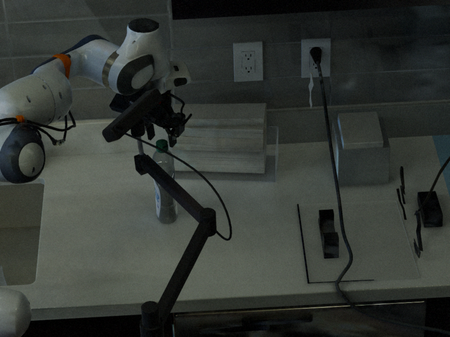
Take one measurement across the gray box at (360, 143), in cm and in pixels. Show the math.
Actual span ≈ 18.4 cm
Endpoints: (359, 112), (363, 184)
Span in pixels = √((363 - 359)² + (184 - 112)²) = 72 px
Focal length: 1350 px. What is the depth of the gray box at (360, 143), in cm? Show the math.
Distance = focal length · actual span / span in pixels = 1350 · 18.4 / 72 = 345.0 cm
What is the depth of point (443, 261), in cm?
320.7
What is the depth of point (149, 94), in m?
2.858
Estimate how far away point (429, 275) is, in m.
3.170
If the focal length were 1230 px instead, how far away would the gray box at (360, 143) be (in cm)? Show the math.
Distance = focal length · actual span / span in pixels = 1230 · 18.4 / 72 = 314.3 cm
